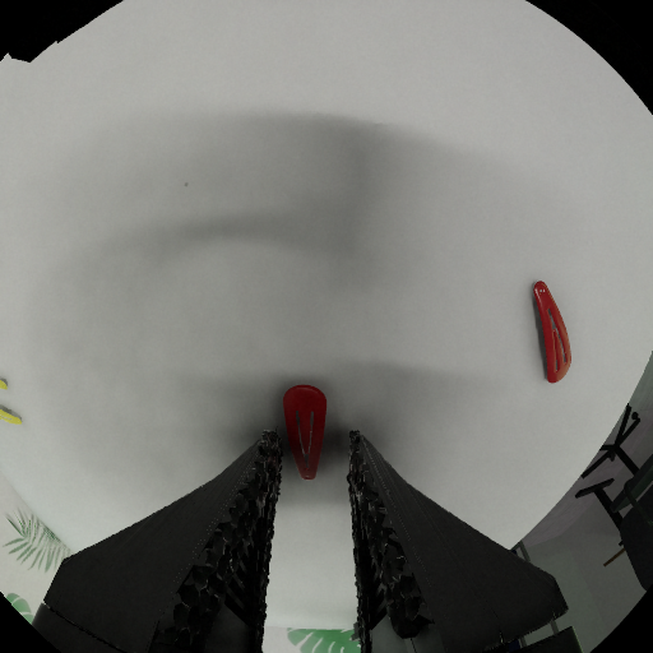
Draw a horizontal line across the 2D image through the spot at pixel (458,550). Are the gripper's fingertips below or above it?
above
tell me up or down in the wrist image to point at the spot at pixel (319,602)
down
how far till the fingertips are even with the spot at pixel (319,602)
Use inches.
0.3
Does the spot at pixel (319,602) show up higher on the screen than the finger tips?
no
